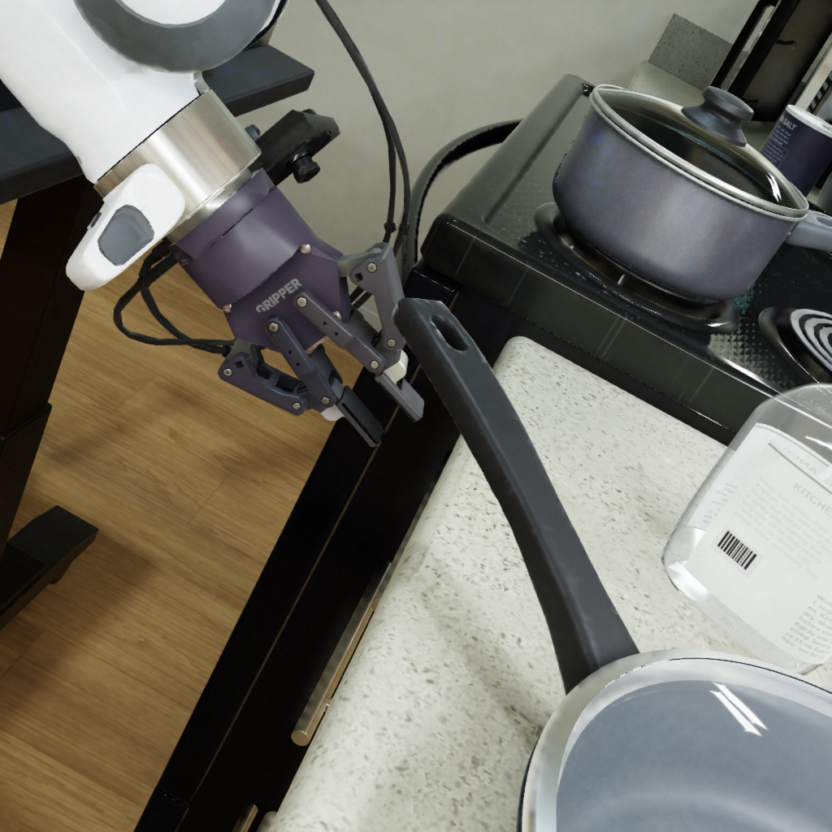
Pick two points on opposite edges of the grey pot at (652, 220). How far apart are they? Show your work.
Real size ~ 17.7 cm
Opposite edges: (563, 155), (767, 263)
Size in pixels = sqrt((767 - 563)**2 + (263 - 155)**2) = 231 px
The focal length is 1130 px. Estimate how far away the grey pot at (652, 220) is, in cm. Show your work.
Depth = focal length * real size / size in pixels = 1130 * 17.7 / 231 = 86.6 cm
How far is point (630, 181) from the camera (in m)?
0.827
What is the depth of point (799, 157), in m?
1.458
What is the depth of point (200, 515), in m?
1.895
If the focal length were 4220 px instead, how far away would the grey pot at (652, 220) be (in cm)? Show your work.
Depth = focal length * real size / size in pixels = 4220 * 17.7 / 231 = 323.4 cm
